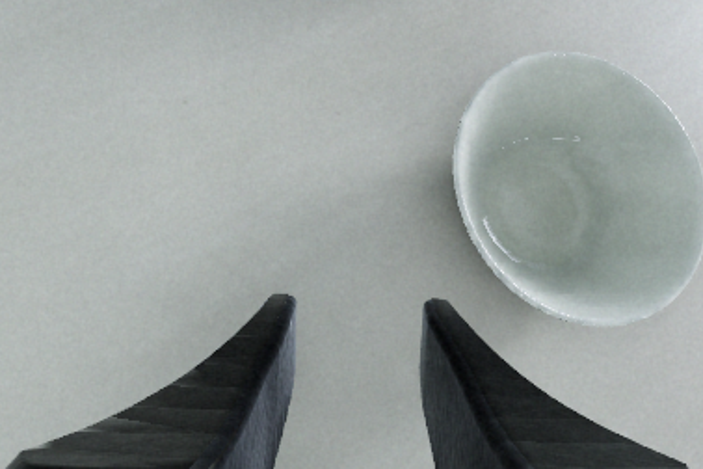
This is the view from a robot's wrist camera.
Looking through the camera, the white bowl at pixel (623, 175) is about 28.9 cm away.
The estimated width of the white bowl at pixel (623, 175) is 12.0 cm.
